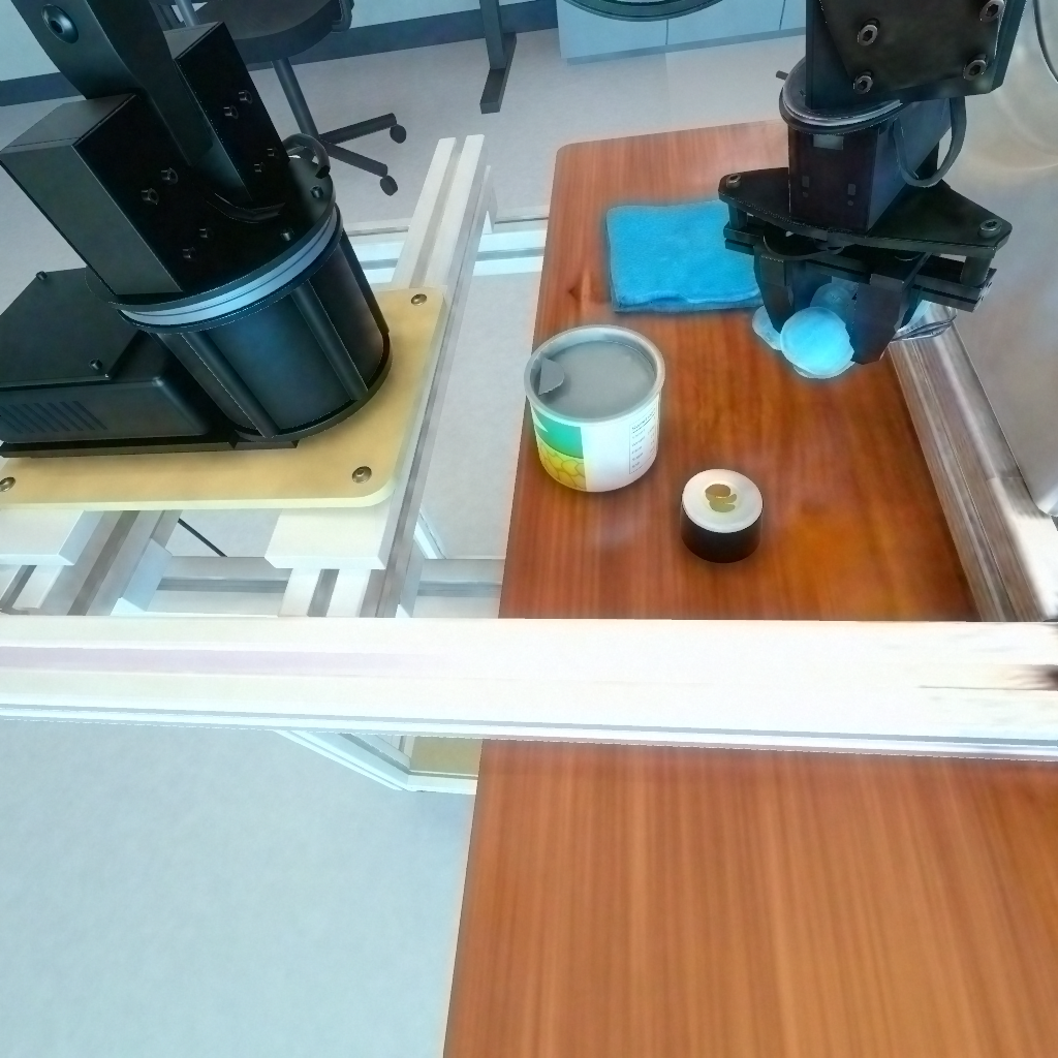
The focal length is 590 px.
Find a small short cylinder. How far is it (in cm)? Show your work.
Pixel: (734, 509)
Edges: (718, 563), (724, 469)
Apparent size = sqrt((724 - 718)**2 + (563 - 469)**2) = 94 px
Real size ~ 4.3 cm
Depth = focal length * real size / apparent size = 590 * 4.3 / 94 = 27.0 cm
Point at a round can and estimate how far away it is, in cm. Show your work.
Pixel: (615, 454)
Edges: (538, 450), (658, 438)
Apparent size = sqrt((658 - 538)**2 + (450 - 438)**2) = 121 px
Real size ~ 6.0 cm
Depth = focal length * real size / apparent size = 590 * 6.0 / 121 = 29.3 cm
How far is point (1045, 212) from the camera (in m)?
0.214
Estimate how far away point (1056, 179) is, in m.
0.208
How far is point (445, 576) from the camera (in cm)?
31.1
